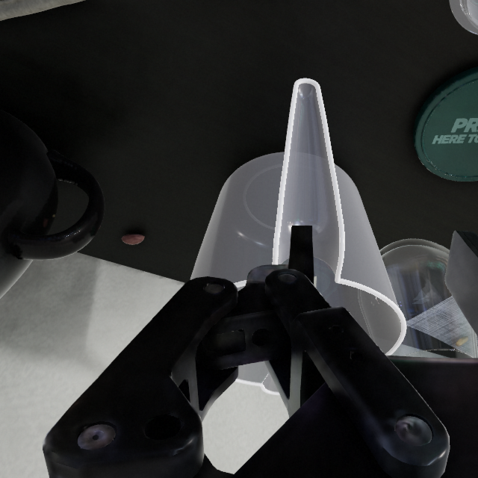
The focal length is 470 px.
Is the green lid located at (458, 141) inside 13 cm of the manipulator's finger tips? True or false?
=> False.
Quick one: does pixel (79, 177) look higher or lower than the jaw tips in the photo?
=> Higher.
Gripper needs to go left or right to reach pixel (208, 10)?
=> left
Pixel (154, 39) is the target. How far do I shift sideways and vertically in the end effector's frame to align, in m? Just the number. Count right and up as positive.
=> (-0.109, 0.069)
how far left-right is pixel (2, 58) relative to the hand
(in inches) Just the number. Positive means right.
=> -7.8
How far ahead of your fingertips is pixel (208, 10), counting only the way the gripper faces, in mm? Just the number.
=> 125
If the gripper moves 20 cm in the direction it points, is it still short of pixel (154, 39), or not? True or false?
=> False.
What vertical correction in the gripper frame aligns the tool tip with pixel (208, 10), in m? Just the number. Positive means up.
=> 0.084
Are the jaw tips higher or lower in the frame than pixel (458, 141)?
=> Lower.
